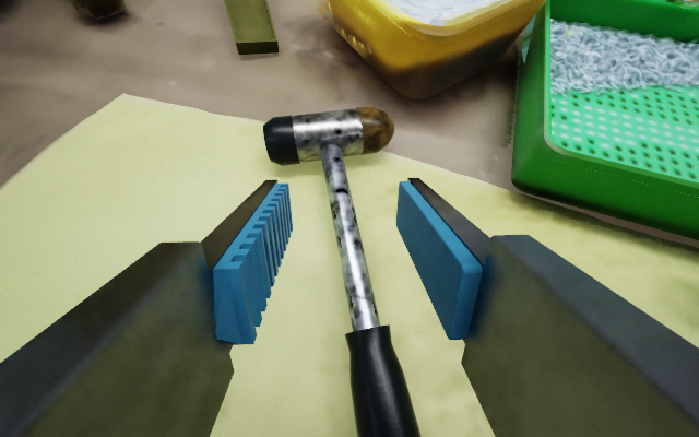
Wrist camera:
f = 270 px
(1) How much distance lies between the yellow box seen at (415, 66) and the black handled hammer seen at (332, 129), point to point? Tell me briefly.
Solution: roughly 6.2 cm
(2) Depth of the black handled hammer seen at (332, 129) from the viewer? Tell me briefly.
Solution: It's about 12.6 cm away.
(3) the depth at the spot at (297, 137)? Tell me briefly.
Solution: Approximately 12.5 cm.
(4) Check: the spot at (602, 207) nearer than 20 cm to camera?
Solution: Yes
(5) Given the spot at (418, 184) and the yellow box seen at (415, 66), return the one closer to the camera. Tell me briefly.
Solution: It looks like the spot at (418, 184) is nearer.
(6) Where along the depth axis is the spot at (404, 408), counting from the camera? Tell me briefly.
Solution: The depth is 8.1 cm.
(7) Give me the range from the camera to the spot at (233, 141). Tell me briefly.
Solution: Its depth is about 15.0 cm.
